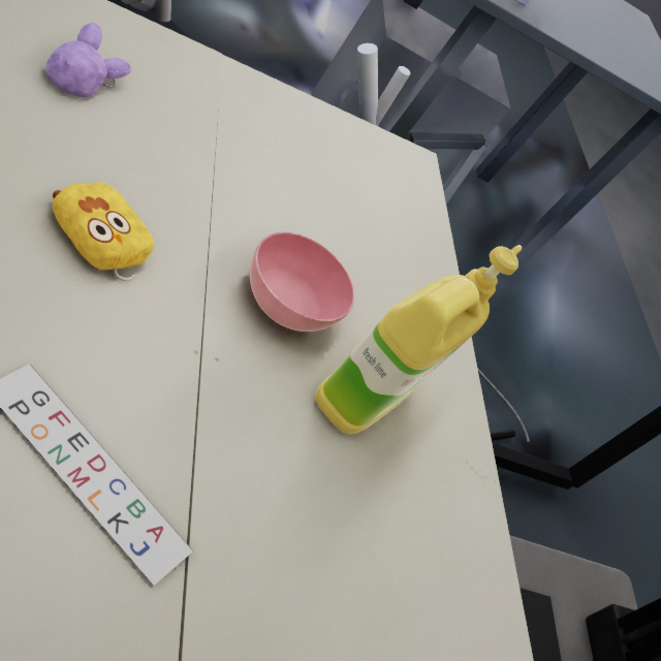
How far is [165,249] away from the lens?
97.8cm

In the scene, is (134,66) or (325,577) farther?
(134,66)

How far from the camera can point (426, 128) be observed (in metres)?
2.609

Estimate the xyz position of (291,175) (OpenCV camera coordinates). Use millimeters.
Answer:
(-54, -219, 1192)

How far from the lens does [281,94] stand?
1304 mm

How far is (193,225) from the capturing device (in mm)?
1026

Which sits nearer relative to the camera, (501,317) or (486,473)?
(486,473)

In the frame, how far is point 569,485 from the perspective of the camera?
2.211 m

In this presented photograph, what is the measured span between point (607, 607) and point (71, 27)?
4.800 feet

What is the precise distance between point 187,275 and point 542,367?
5.991 feet

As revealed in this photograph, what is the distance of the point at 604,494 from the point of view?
238.2cm

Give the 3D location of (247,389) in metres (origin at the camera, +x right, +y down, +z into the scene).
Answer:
(-0.090, 0.064, 0.916)

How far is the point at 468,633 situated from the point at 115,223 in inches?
22.29

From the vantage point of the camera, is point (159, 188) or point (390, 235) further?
point (390, 235)

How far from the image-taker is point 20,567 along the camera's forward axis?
68.1cm

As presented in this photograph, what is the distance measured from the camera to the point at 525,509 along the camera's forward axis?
2.174m

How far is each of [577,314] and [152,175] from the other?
2.139 metres

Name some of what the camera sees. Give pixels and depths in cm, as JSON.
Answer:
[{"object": "purple plush toy", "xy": [74, 68], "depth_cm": 102.4}, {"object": "yellow bottle", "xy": [379, 381], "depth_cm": 88.8}, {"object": "pink bowl", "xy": [280, 279], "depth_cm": 104.5}, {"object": "yellow plush toy", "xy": [108, 224], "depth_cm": 89.6}, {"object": "white strip", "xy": [17, 400], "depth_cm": 76.3}]
